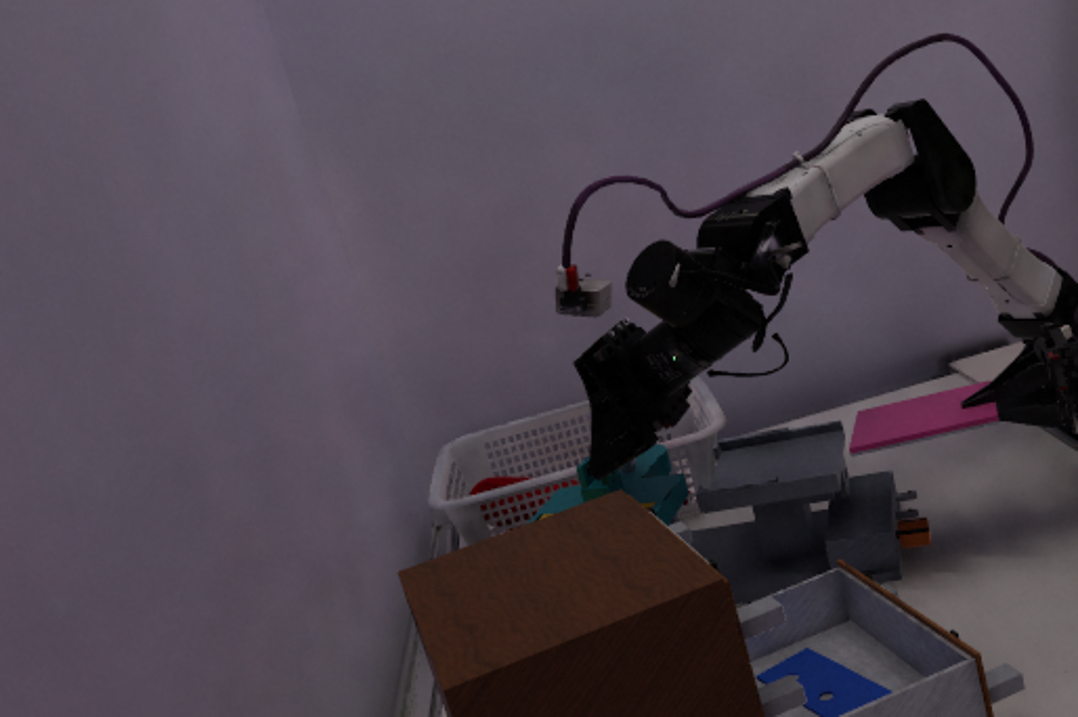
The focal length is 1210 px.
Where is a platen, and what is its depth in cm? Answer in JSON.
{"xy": [896, 426], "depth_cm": 109.7}
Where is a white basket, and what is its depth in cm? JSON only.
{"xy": [449, 476], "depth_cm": 149.4}
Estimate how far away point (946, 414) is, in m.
1.088
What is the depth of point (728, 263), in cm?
101.4
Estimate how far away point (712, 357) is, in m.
1.033
